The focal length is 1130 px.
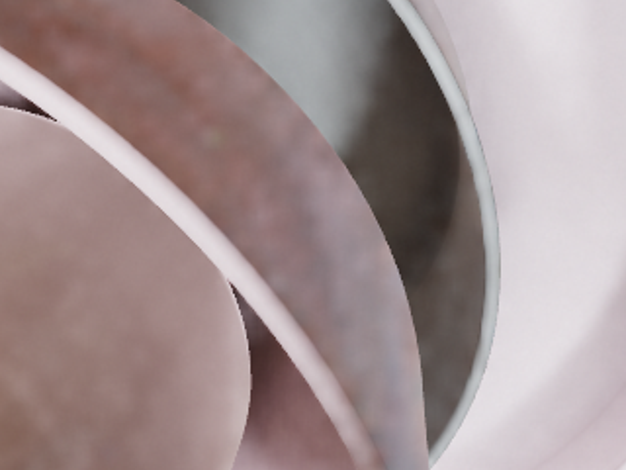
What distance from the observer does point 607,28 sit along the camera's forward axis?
0.564 ft

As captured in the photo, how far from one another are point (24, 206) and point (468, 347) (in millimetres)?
71

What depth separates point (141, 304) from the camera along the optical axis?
10.3 cm

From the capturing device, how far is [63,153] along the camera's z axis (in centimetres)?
11.2

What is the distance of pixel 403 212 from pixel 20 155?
0.094 meters

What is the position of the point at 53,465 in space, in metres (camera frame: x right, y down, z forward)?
(-0.019, 0.017, 0.082)

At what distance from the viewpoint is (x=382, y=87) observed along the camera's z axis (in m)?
0.183

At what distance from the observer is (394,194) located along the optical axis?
19.1cm

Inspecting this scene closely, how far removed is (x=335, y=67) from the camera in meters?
0.184

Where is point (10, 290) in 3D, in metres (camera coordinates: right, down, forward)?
(-0.024, 0.004, 0.090)

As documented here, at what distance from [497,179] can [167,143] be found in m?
0.120

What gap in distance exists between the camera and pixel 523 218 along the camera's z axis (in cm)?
19.0

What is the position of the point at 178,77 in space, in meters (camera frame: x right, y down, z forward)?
(-0.010, -0.012, 0.088)

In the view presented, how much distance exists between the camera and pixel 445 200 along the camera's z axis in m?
0.186

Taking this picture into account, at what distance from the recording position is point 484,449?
0.212 meters
